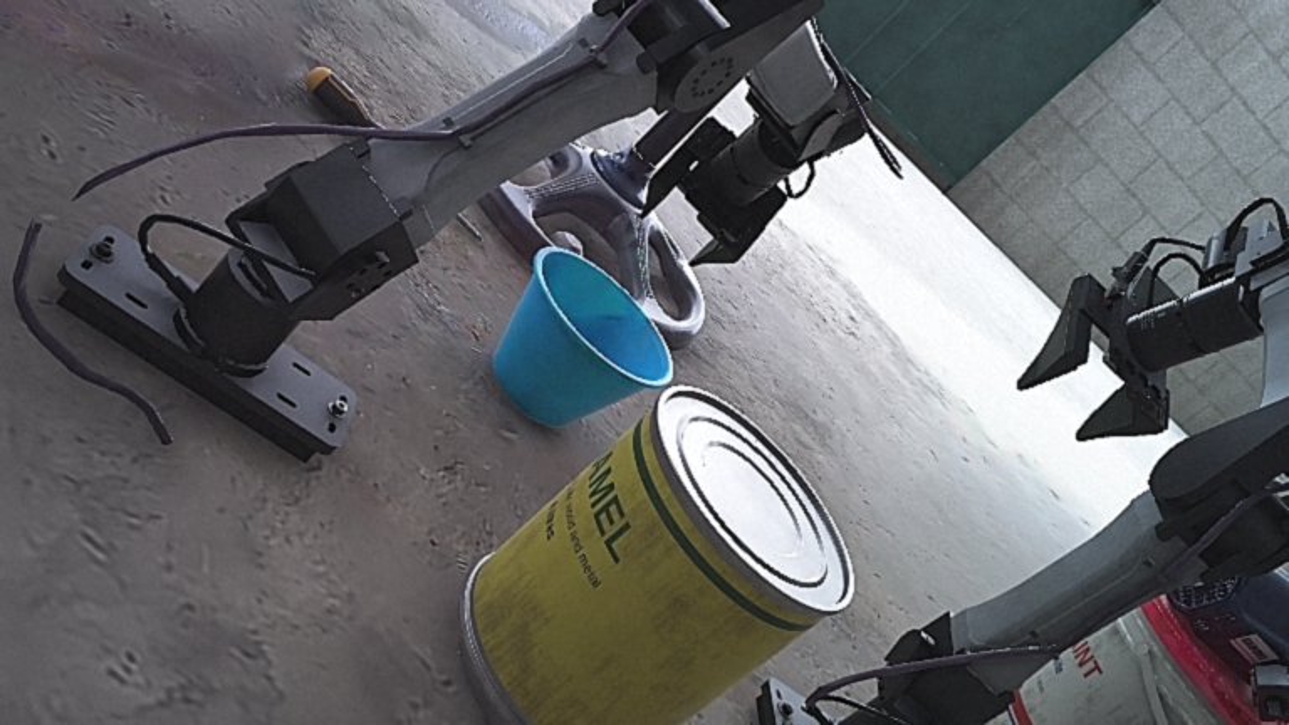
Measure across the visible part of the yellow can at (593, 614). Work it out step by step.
Physical span ≈ 25.8 cm
Opposite edges: (475, 699), (797, 469)
Span in the image = √((797 − 475)² + (699 − 469)²) = 396 px
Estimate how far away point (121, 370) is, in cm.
68.2
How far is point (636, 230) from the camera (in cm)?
136.6
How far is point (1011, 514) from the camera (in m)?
2.061
